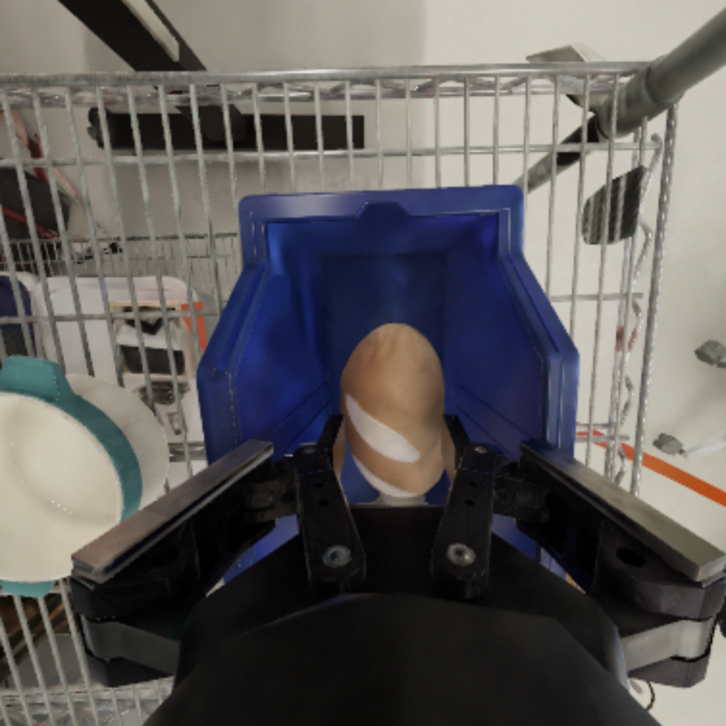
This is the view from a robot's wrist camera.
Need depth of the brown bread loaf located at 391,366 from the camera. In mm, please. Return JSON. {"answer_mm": 161}
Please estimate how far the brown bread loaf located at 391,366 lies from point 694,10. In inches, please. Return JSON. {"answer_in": 52.0}
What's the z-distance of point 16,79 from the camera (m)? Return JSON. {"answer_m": 0.233}
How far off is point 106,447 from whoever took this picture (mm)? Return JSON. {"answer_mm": 220}
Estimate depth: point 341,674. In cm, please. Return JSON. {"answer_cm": 3.3}
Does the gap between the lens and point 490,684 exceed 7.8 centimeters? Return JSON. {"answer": false}
